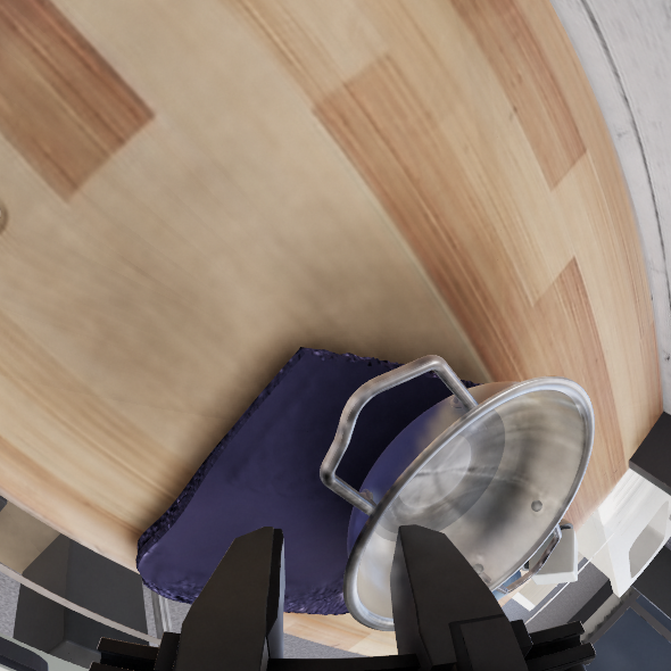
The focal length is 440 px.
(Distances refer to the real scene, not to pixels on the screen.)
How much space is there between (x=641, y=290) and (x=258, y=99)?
20.5cm

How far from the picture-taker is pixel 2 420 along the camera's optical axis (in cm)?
9.4

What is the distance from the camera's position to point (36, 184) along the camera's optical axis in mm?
81

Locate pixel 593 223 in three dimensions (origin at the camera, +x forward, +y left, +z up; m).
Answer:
(0.158, -0.108, 0.045)

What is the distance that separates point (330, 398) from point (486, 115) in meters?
0.099

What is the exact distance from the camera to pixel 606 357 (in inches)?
7.62

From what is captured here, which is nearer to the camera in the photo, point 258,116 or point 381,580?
point 258,116

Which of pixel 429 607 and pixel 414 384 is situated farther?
pixel 414 384

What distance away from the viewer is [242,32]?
0.088 meters

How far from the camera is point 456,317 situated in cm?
14.2

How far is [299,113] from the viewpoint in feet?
0.331

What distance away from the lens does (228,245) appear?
0.345 ft

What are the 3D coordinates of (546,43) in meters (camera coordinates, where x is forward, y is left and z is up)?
(0.122, -0.078, 0.104)

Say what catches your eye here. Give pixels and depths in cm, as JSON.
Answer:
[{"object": "silver pot", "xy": [469, 483], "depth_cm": 15.6}]

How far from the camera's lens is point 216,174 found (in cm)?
9.8

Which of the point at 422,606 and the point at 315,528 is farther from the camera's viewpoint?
the point at 315,528

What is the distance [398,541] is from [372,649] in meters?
0.165

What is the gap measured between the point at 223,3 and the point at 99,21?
0.099 feet
